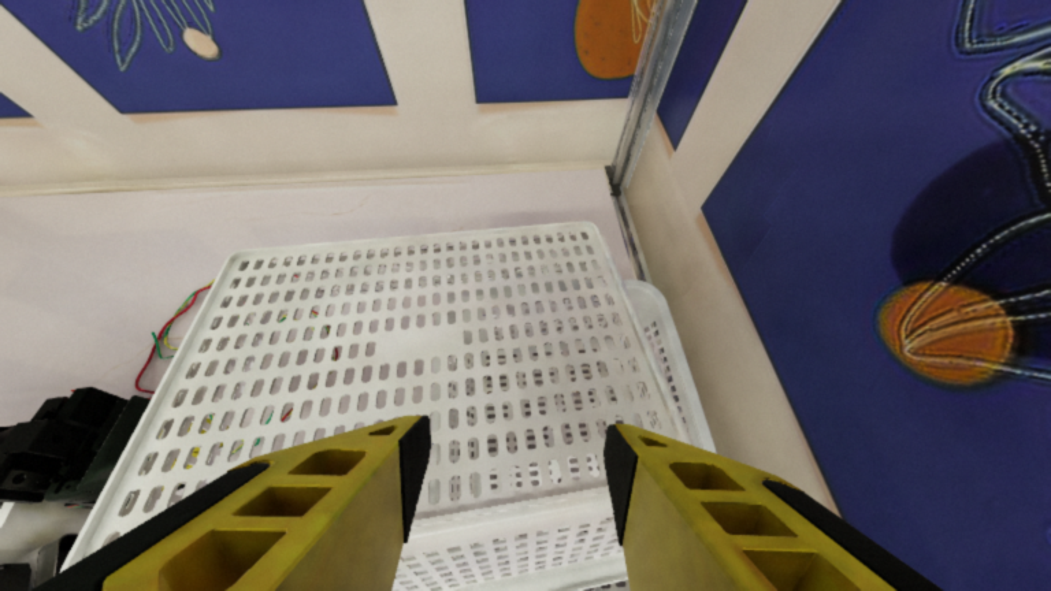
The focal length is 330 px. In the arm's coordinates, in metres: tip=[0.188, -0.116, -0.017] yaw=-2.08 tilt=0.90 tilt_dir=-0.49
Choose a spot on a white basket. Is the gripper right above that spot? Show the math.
White basket: at (445, 524)
Spot straight below the gripper: (519, 450)
Offset right in the picture ≈ -0.032 m
Offset up in the picture ≈ -0.031 m
Picture right, in the arm's axes = (cos(yaw), sin(yaw)) = (cos(-2.08), sin(-2.08)) = (-0.487, -0.873)
Picture up, in the arm's axes = (-sin(yaw), cos(yaw)) = (0.873, -0.487)
Move = offset right × picture right + offset up × picture up = -0.032 × (-0.487, -0.873) + (-0.031) × (0.873, -0.487) = (-0.011, 0.043) m
New position = tip + move = (0.188, -0.116) + (-0.011, 0.043) = (0.177, -0.073) m
Distance to move = √((-0.011)² + 0.043²) = 0.044 m
Lined up (within 0.02 m)? 0.044 ≥ 0.02, so no
